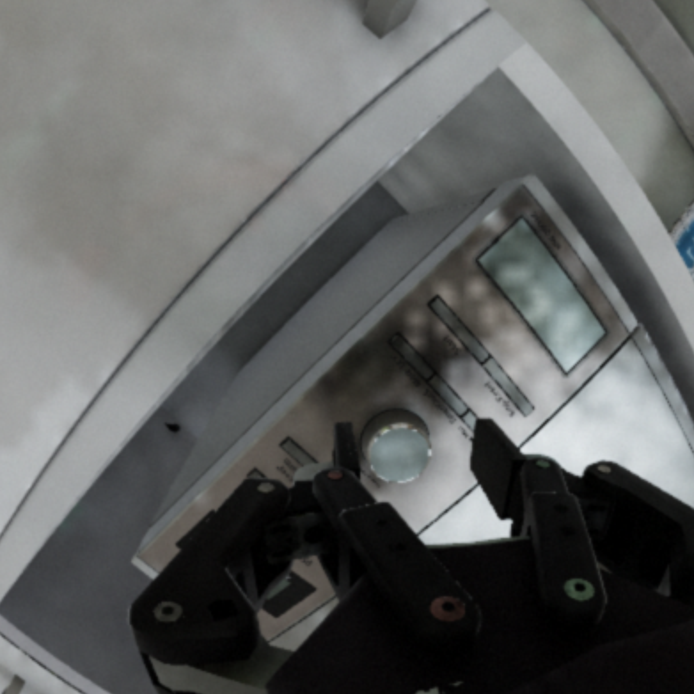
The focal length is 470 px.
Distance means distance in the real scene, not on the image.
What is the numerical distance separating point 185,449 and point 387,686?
20.21 inches

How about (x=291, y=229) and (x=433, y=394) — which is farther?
(x=433, y=394)

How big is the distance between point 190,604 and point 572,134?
0.19m

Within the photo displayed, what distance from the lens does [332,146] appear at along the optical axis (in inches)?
6.04

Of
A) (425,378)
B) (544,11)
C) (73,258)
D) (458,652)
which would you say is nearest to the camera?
(458,652)

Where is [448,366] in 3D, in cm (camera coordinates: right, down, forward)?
(4.1, 0.8, 18.9)

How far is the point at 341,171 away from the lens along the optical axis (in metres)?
0.16

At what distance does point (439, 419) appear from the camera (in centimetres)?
19.4

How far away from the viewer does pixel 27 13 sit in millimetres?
129

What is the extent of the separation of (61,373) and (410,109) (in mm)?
169

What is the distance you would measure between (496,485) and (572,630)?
0.258ft

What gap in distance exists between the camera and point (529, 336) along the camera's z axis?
7.39 inches

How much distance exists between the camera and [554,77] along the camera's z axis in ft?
0.49

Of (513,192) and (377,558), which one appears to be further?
(513,192)

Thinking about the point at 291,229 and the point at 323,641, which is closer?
the point at 323,641

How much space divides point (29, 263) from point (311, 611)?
21.1 centimetres

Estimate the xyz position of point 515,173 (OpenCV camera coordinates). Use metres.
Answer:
(0.085, -0.089, 0.216)

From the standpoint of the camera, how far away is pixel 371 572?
0.266 ft

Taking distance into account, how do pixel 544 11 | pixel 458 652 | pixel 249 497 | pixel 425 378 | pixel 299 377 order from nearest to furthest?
pixel 458 652, pixel 249 497, pixel 425 378, pixel 299 377, pixel 544 11

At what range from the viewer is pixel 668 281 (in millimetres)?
172

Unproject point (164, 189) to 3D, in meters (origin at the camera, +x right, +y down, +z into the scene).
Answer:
(-0.065, -0.057, 0.153)

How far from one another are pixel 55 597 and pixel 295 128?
31.5 cm

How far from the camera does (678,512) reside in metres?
0.09
